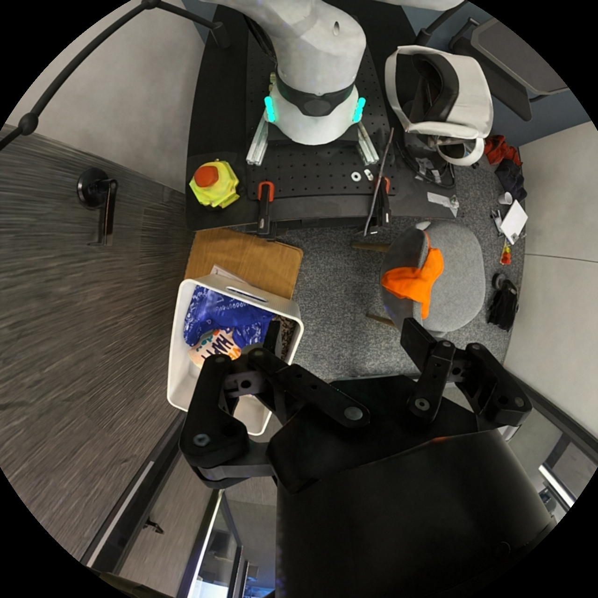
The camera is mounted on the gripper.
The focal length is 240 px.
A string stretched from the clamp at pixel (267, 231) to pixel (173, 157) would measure 829 millimeters.
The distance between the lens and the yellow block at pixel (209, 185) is 346 millimeters.
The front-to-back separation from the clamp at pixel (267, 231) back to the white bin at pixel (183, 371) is 225 millimeters.
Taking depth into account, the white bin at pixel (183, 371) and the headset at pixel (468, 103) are 901 millimeters apart.
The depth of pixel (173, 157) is 824 millimeters.
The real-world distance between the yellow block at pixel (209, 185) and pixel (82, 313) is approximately 397 millimeters.
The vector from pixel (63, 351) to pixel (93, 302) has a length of 138 millimeters.
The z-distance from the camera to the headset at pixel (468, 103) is 196 millimeters.
